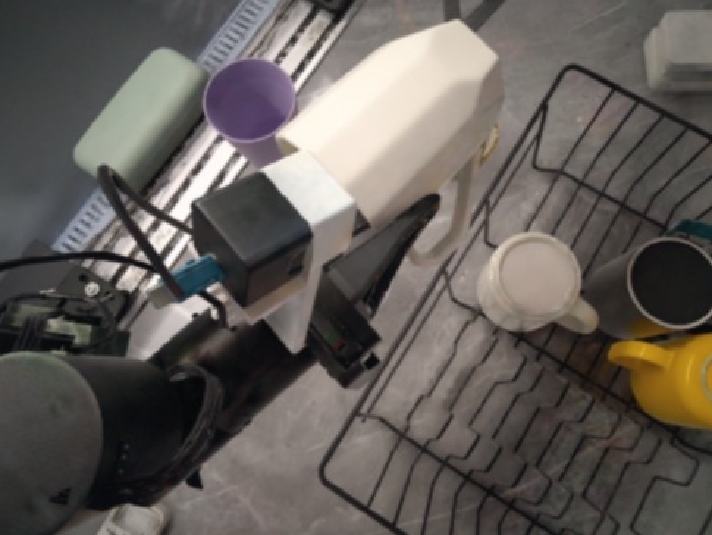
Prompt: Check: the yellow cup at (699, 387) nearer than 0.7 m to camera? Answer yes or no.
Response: Yes

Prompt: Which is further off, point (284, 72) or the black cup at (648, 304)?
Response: Point (284, 72)

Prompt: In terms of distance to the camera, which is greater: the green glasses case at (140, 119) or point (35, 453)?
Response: The green glasses case at (140, 119)

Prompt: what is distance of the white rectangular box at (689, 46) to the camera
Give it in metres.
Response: 0.536 m

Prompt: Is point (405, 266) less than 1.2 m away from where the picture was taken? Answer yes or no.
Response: Yes

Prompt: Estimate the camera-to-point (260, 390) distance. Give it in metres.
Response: 0.242 m

